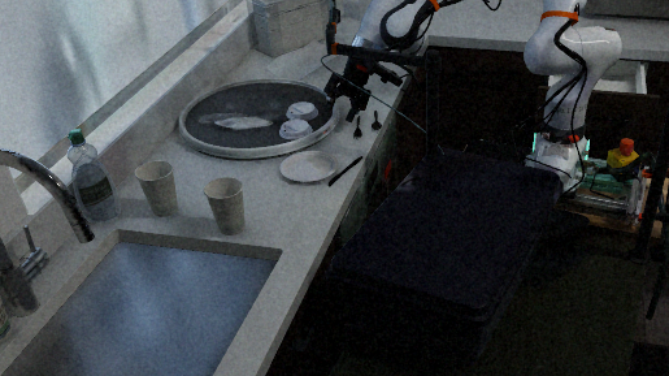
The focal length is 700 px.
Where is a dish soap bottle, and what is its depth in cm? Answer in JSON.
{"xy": [98, 207], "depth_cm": 163.8}
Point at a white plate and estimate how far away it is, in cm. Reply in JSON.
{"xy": [315, 163], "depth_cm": 186.5}
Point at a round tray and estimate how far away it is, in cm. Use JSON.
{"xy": [255, 146], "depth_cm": 189.4}
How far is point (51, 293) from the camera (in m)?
1.476
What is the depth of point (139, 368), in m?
1.359
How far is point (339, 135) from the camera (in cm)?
198.0
